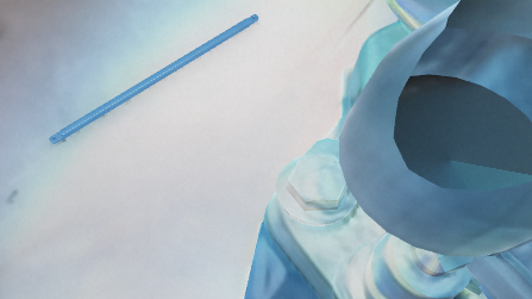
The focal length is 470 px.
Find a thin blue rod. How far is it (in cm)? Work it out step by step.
Position in the image: (88, 118)
Opposite edges: (50, 141), (258, 16)
Apparent size = √((258 - 50)² + (141 - 16)²) = 243 px
Real size ≈ 9.7 cm
Distance from the camera = focal length · real size / apparent size = 470 · 9.7 / 243 = 18.8 cm
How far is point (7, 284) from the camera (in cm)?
15.7
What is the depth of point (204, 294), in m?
0.156
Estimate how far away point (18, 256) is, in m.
0.161
